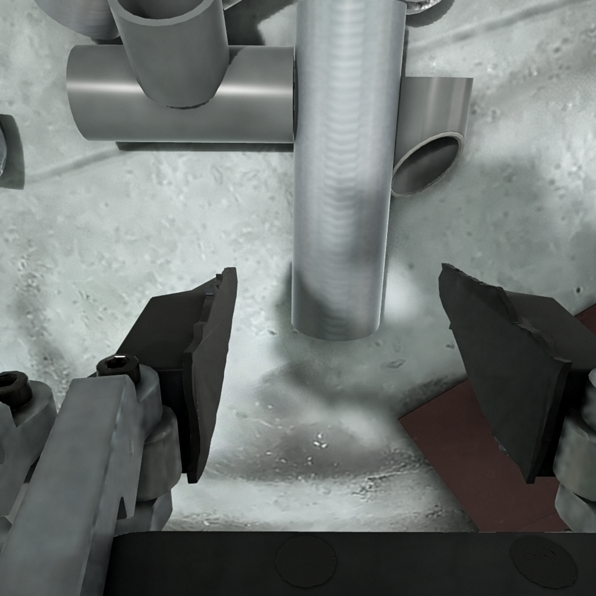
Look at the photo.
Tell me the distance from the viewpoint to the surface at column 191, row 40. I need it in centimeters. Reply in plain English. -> 12.4 cm or so.
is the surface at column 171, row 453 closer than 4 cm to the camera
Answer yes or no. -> no
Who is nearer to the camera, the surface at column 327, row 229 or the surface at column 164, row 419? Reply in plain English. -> The surface at column 164, row 419 is nearer.
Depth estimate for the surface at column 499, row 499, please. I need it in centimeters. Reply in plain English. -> It's roughly 22.8 cm from the lens.
